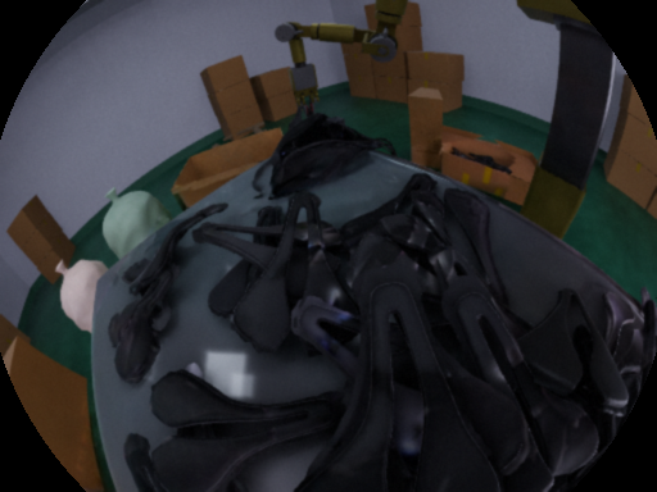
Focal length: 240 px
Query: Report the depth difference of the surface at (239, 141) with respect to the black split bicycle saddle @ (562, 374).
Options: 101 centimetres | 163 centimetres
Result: 163 centimetres
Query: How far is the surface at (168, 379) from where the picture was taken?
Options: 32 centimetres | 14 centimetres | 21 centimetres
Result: 21 centimetres
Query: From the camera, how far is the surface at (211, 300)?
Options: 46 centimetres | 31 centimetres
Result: 31 centimetres
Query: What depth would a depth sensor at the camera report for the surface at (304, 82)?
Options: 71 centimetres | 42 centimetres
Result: 71 centimetres
